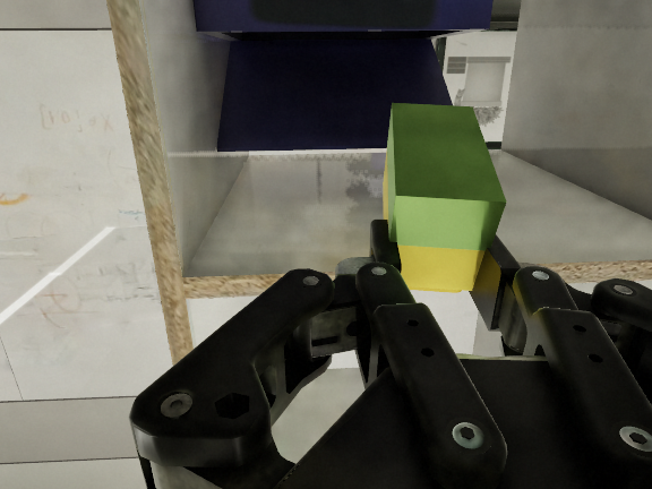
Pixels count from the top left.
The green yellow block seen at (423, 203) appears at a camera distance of 12.9 centimeters.
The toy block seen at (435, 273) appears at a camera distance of 14.8 centimeters.
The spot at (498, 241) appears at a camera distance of 14.2 centimeters.
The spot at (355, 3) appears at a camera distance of 25.9 centimeters.
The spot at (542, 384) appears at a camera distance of 8.4 centimeters.
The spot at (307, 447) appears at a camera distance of 48.7 centimeters.
